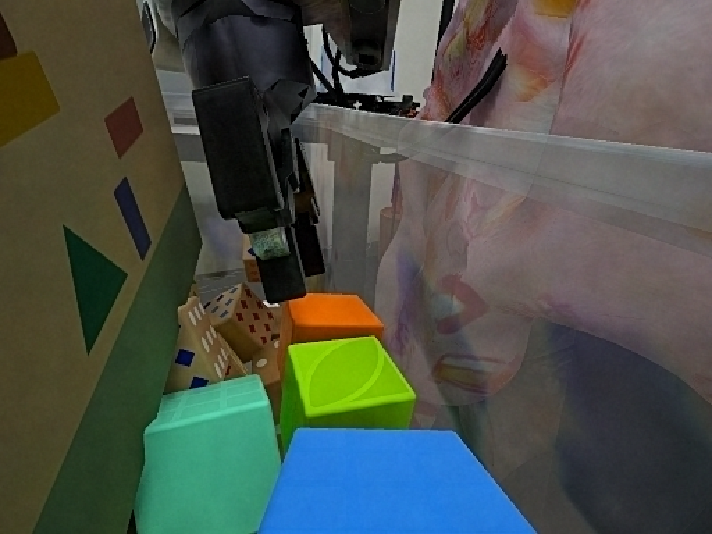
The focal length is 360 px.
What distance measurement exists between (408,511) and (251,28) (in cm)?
21.8

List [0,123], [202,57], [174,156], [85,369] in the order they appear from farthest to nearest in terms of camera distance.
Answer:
[174,156] → [202,57] → [85,369] → [0,123]

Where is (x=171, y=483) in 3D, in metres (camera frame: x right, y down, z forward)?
(-0.074, 0.087, 0.144)

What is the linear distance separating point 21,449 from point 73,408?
1.9cm

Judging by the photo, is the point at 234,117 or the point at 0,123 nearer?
the point at 0,123

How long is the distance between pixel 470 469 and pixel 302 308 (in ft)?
0.486

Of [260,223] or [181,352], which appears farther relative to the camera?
[181,352]

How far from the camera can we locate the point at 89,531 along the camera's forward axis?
10.3 centimetres

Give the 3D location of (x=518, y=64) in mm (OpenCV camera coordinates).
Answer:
(97, -122, 214)

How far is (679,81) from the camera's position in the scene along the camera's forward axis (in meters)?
0.134

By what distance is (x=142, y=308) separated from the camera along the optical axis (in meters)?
0.150

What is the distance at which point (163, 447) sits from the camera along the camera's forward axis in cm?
14.4

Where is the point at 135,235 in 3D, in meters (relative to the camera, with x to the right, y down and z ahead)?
(-0.092, -0.013, 0.149)

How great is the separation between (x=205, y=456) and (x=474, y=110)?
0.254 metres

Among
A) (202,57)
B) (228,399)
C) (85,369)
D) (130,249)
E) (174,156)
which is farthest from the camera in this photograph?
(174,156)

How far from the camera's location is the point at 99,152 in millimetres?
125

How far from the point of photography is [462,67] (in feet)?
1.005

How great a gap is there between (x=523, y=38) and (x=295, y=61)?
0.133 metres

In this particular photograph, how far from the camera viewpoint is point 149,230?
0.164 metres

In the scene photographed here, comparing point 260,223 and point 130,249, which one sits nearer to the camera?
point 130,249

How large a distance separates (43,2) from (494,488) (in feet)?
0.589

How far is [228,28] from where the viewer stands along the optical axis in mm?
182

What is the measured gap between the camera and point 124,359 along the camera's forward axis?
0.131 meters
